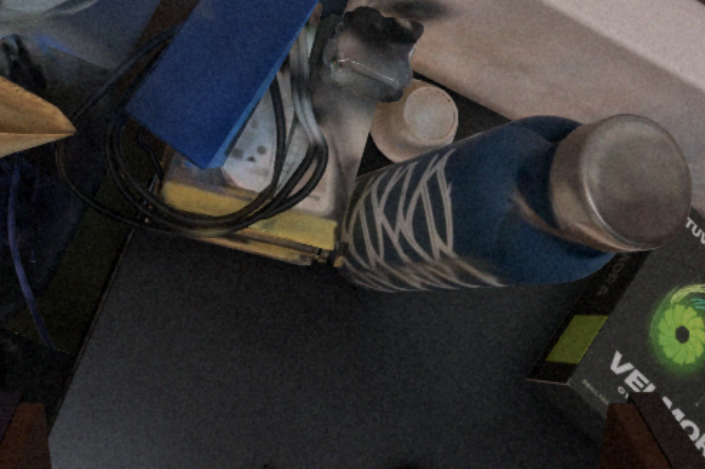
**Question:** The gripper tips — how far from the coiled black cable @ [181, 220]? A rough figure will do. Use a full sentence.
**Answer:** Measured at the fingertips, my distance to the coiled black cable @ [181, 220] is 0.37 metres.

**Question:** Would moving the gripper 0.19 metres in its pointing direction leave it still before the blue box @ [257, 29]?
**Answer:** Yes

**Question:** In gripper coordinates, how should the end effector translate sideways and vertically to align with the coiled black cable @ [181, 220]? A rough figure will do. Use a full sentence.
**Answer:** The sideways and vertical offset from the gripper's axis to the coiled black cable @ [181, 220] is 0.06 metres to the left and 0.13 metres down.

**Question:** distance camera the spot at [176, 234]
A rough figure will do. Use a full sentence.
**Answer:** The z-distance from the camera to the spot at [176, 234] is 0.49 metres.

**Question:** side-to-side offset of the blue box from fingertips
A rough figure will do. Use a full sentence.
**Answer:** Measured left/right from the fingertips, the blue box sits 0.02 metres to the left.

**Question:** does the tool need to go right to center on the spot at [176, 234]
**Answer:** No

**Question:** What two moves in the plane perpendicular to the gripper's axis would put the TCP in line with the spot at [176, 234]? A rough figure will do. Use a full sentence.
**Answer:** Aligning the claw with the spot at [176, 234] in the gripper's own frame takes 0.07 metres to the left and 0.14 metres down.

